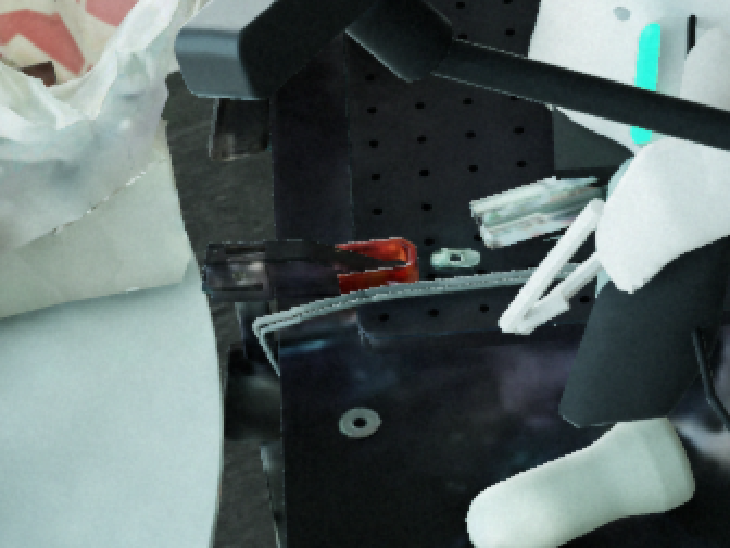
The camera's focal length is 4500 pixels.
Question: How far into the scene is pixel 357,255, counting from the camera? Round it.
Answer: 7 ft

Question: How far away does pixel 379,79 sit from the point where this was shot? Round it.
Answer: 8 ft

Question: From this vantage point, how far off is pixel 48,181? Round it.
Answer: 7 ft

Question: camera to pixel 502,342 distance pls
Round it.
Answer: 7 ft

